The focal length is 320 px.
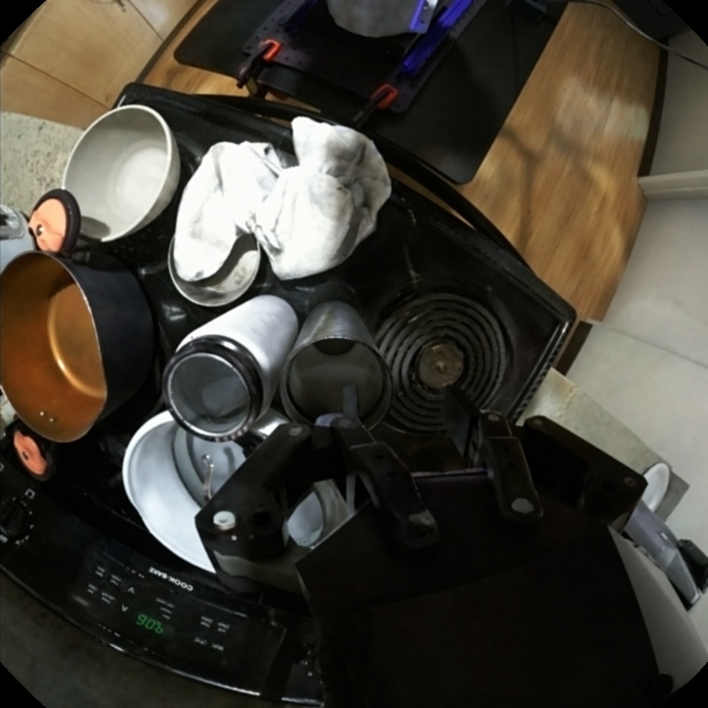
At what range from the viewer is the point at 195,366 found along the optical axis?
237 millimetres

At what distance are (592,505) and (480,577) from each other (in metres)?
0.052

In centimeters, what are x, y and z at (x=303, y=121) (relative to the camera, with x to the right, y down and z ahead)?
(-6.3, -29.1, 32.9)

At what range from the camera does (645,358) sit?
0.933 metres

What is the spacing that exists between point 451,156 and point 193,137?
0.389 meters

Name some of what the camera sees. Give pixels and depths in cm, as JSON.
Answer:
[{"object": "white towel", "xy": [255, 198], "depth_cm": 29.4}, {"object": "pot", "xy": [57, 306], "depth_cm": 33.8}, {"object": "bowl", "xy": [107, 180], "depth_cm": 28.4}, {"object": "white bottle", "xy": [214, 369], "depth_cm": 27.4}]

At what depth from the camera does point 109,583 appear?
248mm

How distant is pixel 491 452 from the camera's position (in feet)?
0.305

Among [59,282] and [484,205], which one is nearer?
[59,282]

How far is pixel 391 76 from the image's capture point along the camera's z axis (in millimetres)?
384

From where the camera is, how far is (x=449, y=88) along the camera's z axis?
0.404 meters

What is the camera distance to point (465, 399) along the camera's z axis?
145mm

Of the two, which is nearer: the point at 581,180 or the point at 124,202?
the point at 124,202

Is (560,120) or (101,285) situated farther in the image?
(560,120)

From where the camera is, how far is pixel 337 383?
31.7cm

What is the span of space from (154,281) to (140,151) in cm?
17.6

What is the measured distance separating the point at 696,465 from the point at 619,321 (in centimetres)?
92.4

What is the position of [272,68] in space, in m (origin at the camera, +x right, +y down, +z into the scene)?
(-0.135, -0.476, 0.378)
